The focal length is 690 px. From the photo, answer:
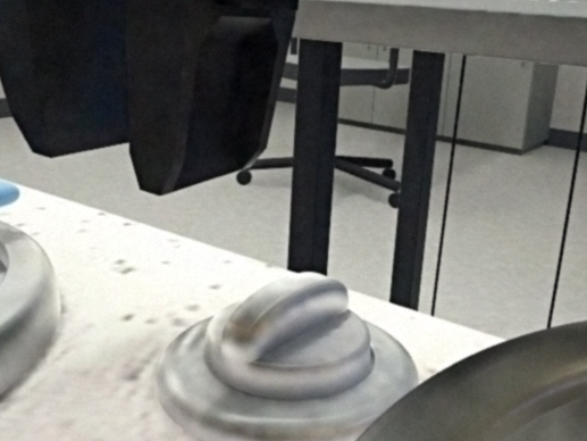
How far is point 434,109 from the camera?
94.9cm

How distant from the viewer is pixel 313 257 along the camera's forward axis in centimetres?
77.5

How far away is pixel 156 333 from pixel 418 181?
0.839m

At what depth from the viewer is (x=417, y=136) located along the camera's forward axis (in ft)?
3.142

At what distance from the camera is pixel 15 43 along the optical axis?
139 mm

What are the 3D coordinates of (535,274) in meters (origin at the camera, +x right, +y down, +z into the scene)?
(0.666, 0.149, 1.860)

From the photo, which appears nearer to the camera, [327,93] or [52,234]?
[52,234]

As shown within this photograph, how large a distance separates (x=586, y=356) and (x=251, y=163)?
8.8cm

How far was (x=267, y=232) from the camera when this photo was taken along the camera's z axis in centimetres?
209.2

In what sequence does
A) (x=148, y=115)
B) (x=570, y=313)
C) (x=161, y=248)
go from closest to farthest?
1. (x=148, y=115)
2. (x=161, y=248)
3. (x=570, y=313)

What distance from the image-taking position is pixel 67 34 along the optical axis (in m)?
0.141

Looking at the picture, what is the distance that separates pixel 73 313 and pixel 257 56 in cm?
8.3

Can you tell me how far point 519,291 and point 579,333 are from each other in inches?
69.96

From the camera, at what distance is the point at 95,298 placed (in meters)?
0.181

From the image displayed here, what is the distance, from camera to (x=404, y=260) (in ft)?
3.332

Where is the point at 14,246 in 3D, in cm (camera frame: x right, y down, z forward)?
(-7.1, 0.6, 18.0)

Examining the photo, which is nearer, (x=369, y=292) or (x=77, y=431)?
(x=77, y=431)
